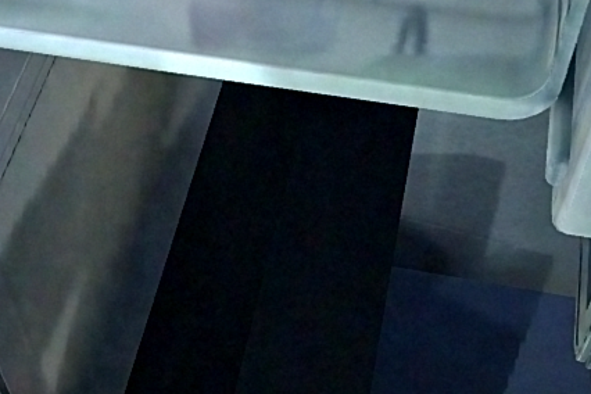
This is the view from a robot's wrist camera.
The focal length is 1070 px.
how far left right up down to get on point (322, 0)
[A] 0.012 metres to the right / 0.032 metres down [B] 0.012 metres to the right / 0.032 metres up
B
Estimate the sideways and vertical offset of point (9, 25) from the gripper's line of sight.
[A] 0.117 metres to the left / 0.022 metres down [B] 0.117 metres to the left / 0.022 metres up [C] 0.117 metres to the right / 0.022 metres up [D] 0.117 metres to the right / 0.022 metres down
B
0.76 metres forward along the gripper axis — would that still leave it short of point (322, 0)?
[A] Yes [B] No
B
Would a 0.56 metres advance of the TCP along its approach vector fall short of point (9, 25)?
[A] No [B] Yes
A
